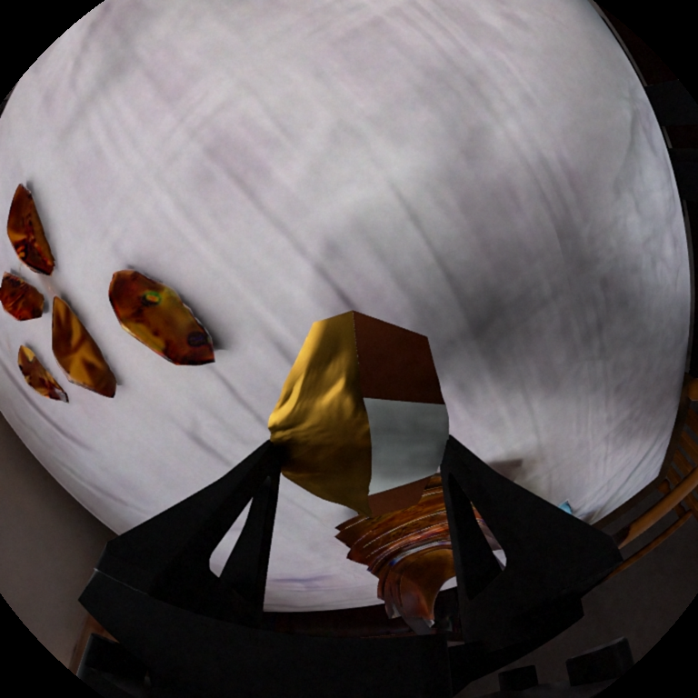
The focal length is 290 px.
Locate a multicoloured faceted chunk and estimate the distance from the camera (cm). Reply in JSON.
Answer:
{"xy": [405, 430], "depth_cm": 9.8}

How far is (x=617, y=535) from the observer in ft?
0.973

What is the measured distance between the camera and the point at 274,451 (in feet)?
0.347

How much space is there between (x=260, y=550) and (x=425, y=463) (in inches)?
2.75

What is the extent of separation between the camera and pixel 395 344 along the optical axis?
8.6 centimetres

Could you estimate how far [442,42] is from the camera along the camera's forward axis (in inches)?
3.41

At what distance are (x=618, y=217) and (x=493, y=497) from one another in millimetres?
196

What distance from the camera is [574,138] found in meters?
0.102

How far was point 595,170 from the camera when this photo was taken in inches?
4.27

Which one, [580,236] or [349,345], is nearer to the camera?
[349,345]

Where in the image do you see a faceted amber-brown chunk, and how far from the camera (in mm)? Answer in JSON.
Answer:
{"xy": [134, 311], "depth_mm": 135}

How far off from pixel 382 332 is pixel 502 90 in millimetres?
151

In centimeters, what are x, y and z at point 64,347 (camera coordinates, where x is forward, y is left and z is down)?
(15.1, 21.9, -0.1)

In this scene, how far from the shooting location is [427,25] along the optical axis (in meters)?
0.082

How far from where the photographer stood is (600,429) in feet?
0.653

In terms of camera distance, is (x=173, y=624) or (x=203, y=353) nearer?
(x=173, y=624)

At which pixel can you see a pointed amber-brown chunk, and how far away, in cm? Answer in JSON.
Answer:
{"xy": [71, 348], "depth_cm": 15.5}

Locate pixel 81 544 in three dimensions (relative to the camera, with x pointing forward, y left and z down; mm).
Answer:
(325, 556, 407)

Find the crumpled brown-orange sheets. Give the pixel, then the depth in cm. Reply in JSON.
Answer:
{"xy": [419, 603], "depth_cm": 22.4}

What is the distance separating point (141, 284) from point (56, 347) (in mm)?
106

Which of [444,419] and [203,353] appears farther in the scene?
[203,353]
